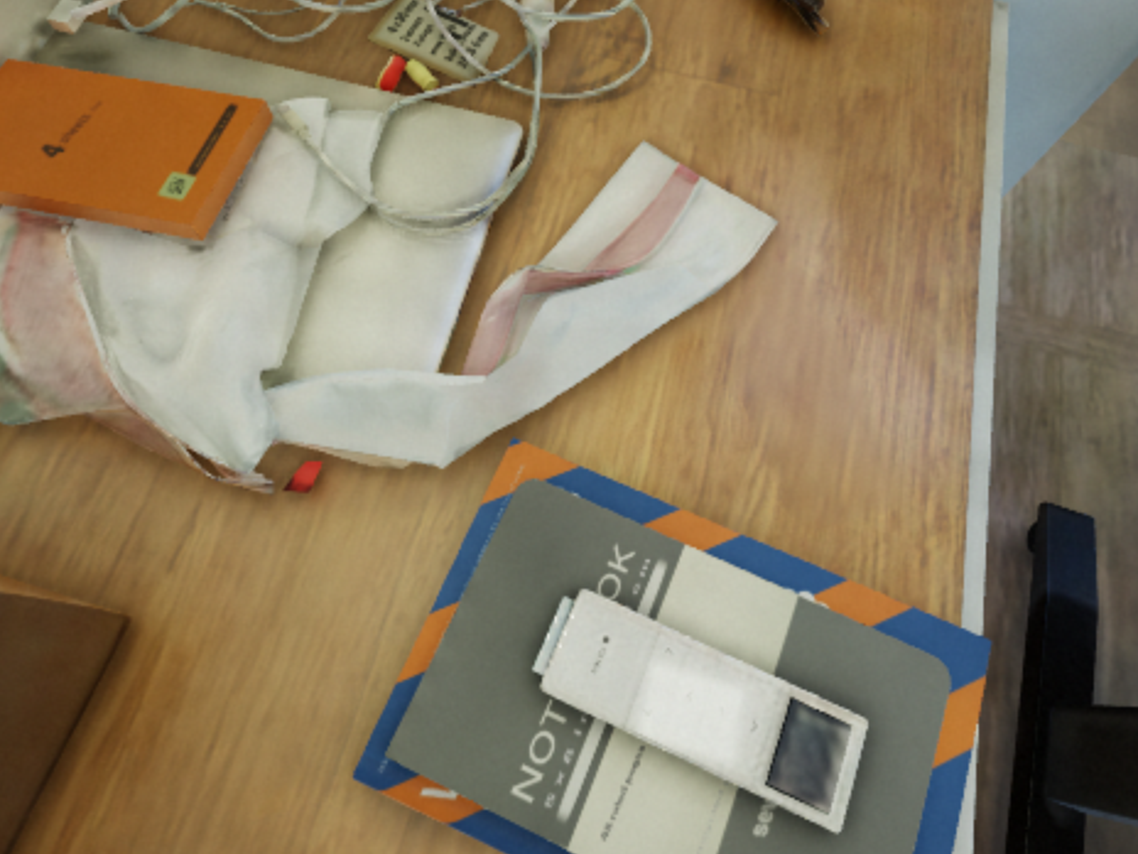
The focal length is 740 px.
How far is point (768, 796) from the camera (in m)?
0.29
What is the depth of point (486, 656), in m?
0.32
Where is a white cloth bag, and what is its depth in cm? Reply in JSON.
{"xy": [45, 330], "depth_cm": 36.7}
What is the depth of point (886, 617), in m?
0.33
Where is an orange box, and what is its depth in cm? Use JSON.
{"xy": [89, 150], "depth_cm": 41.0}
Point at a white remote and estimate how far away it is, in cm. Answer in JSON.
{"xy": [700, 703], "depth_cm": 30.2}
